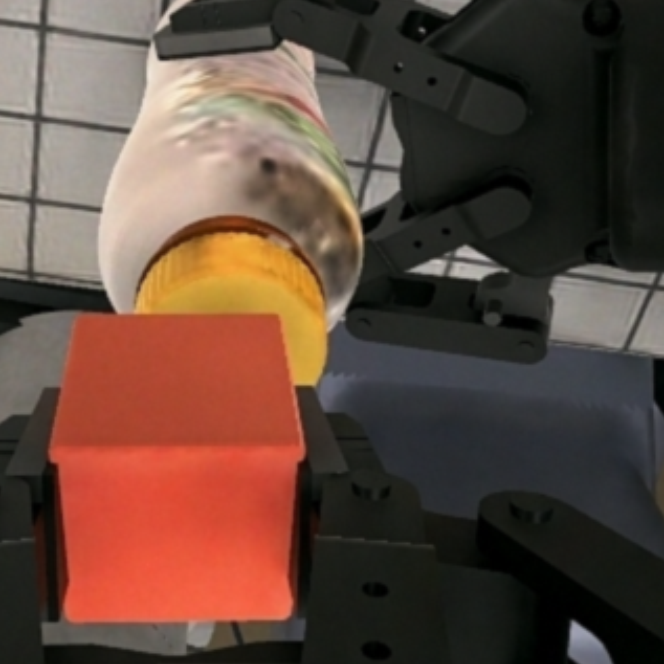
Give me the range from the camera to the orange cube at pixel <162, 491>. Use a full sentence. The distance from the camera to the orange cube at pixel <162, 491> is 12.5 cm.
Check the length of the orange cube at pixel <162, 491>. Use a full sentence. At its longest, the orange cube at pixel <162, 491> measures roughly 4.8 cm.
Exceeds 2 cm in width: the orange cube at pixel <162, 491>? yes
